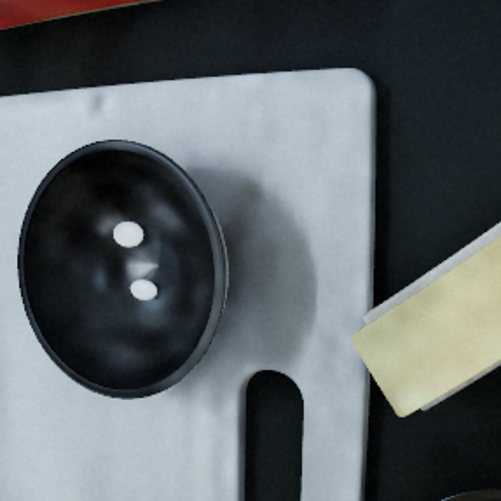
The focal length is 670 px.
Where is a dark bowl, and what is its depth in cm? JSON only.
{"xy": [131, 206], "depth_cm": 22.8}
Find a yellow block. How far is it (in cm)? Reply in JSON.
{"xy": [418, 362], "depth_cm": 16.6}
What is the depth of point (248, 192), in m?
0.215
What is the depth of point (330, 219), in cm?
20.4
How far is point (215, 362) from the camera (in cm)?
21.7
